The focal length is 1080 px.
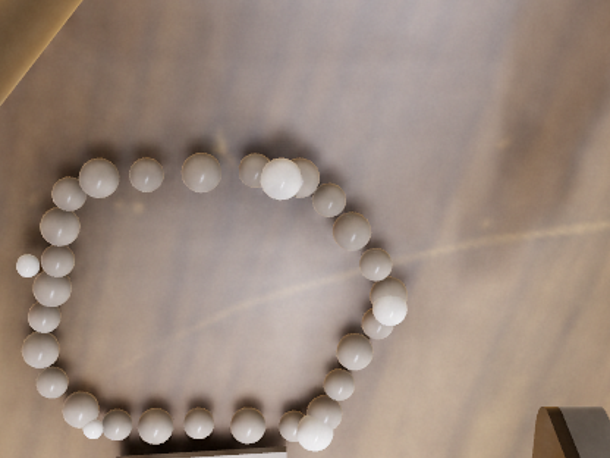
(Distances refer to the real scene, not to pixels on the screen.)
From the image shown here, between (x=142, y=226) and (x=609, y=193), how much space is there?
0.229 feet

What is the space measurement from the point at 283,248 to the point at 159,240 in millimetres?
19

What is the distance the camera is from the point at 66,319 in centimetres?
16.9

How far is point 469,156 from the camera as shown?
0.158m

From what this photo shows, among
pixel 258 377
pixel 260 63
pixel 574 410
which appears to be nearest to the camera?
pixel 574 410

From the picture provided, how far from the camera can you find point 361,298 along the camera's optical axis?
16.9cm

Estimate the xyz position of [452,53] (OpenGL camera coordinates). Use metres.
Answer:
(0.021, 0.025, -0.151)

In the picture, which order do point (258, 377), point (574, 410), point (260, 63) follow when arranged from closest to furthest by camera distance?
1. point (574, 410)
2. point (260, 63)
3. point (258, 377)

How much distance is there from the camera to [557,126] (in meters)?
0.157

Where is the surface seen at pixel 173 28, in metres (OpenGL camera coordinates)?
(-0.018, 0.028, -0.149)

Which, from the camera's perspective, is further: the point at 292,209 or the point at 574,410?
the point at 292,209

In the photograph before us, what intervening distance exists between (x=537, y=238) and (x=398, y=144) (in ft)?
0.088

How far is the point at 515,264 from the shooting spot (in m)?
0.166

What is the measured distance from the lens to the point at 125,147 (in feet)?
0.514

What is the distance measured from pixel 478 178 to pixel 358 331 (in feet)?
0.102

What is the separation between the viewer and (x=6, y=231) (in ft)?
0.532

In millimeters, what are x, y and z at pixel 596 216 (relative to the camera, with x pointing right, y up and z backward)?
(44, 2, -163)

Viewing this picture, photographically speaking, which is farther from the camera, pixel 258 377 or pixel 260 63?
pixel 258 377

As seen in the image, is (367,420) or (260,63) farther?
(367,420)

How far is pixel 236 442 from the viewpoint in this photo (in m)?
0.180

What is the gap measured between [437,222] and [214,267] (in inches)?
1.36

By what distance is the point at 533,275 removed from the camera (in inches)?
6.59
